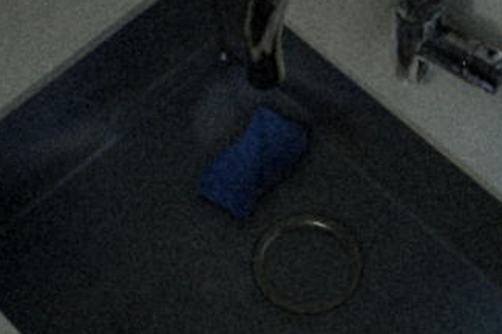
how wide is the blue sponge at 267,149, more than 0.04 m? Yes.
What distance separates the blue sponge at 267,149 from the camera? Approximately 1.45 m.
